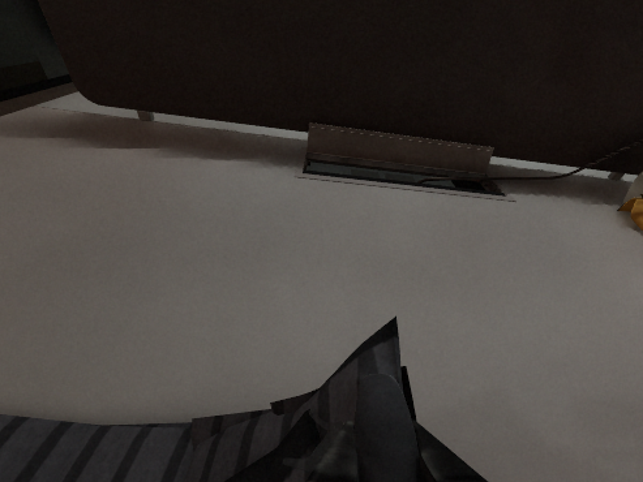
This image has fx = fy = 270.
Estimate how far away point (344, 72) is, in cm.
48.1
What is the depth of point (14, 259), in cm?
24.8
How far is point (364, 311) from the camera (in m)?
0.259
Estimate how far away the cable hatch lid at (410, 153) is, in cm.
54.4
